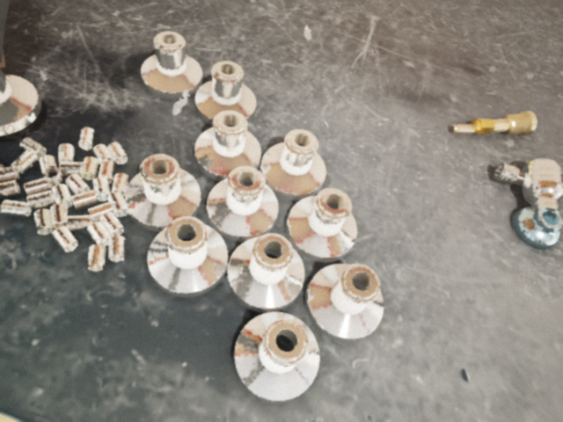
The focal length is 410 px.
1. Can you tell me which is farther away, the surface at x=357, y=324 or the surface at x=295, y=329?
My answer is the surface at x=357, y=324.
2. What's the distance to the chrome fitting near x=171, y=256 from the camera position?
Maybe 27 cm.
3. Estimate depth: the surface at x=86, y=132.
I'd estimate 33 cm.
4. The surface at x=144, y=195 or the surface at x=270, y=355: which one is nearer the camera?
The surface at x=270, y=355 is the nearer one.
